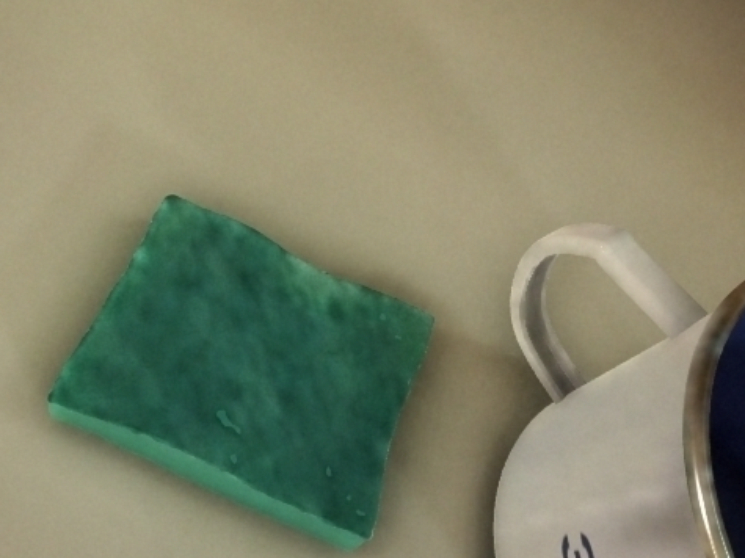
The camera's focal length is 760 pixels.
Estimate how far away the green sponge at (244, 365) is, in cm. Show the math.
Real span ~ 7.6 cm
Edge pixels: (105, 301), (393, 434)
Span in the image = sqrt((393 - 105)**2 + (434 - 301)**2) = 317 px
Distance from the camera = focal length * real span / span in the image = 760 * 7.6 / 317 = 18.2 cm
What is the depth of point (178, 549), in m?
0.18
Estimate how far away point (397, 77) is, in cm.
26.6
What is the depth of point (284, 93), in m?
0.25
